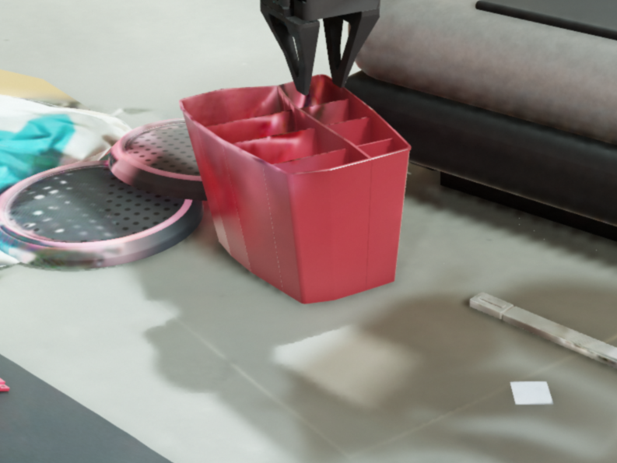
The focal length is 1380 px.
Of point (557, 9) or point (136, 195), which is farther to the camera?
point (136, 195)

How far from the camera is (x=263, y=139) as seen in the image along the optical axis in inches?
46.62

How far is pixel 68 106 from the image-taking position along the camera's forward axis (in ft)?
5.22

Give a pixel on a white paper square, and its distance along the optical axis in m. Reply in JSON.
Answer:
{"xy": [520, 394], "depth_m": 1.039}

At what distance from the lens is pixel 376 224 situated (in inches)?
45.73

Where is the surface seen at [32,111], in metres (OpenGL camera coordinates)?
(-0.297, 0.129, -1.487)

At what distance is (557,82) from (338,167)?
0.665 feet

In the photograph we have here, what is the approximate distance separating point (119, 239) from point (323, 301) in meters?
0.21

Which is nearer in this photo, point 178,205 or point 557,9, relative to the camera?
point 557,9

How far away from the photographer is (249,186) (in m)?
1.16

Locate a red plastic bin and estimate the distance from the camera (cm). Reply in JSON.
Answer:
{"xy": [289, 183], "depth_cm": 110.9}

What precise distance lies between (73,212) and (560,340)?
48.5 centimetres

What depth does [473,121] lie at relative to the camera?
4.042 ft

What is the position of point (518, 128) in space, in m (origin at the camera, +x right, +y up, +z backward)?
(0.184, 0.090, -1.206)

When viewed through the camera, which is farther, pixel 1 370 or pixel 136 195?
pixel 136 195

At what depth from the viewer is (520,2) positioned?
1216mm

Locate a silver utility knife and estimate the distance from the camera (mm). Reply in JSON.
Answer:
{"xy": [487, 306], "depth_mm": 1147}

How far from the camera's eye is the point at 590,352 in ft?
3.54

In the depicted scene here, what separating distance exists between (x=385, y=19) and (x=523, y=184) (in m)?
0.20

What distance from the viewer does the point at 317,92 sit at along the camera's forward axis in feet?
4.27
